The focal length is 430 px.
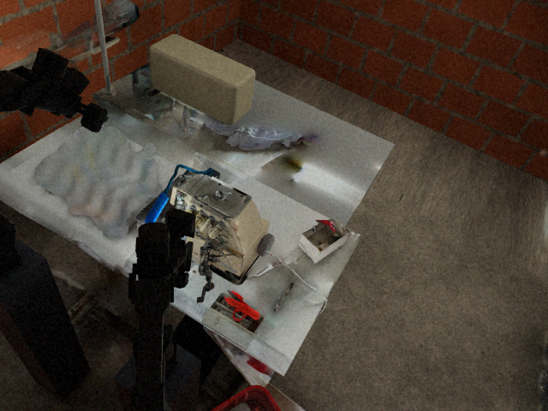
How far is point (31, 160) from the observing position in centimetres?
135.0

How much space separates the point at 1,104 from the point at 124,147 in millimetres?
582

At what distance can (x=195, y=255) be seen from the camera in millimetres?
1165

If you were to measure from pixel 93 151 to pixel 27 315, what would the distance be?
1.759ft

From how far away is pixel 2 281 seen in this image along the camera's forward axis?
3.531ft

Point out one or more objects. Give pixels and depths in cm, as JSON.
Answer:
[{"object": "machine hand wheel", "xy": [267, 245], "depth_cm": 117.2}, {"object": "crumpled fabric", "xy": [76, 169], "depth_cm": 134.9}, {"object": "white box", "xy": [329, 241], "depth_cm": 130.1}, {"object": "metal sewing machine mechanism", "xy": [201, 267], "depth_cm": 105.6}, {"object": "red thread snips", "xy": [238, 302], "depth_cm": 112.0}, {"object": "grey tray", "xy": [223, 319], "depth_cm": 110.0}]

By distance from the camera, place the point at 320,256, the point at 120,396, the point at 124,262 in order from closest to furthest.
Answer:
the point at 120,396 < the point at 124,262 < the point at 320,256

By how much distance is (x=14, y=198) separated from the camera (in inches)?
49.61

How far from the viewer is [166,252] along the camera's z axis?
0.83m

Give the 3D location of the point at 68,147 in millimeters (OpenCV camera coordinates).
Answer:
(-666, -188, 1401)

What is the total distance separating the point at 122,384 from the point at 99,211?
1.659 ft

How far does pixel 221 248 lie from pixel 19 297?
1.798 ft

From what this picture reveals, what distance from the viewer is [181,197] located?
3.623ft

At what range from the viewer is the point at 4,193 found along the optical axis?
126.8cm

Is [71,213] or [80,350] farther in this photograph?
[80,350]

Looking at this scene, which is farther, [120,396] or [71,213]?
[71,213]

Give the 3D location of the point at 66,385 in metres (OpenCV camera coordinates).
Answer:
(-0.764, 0.663, 1.587)

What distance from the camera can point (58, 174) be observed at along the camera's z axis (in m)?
1.32
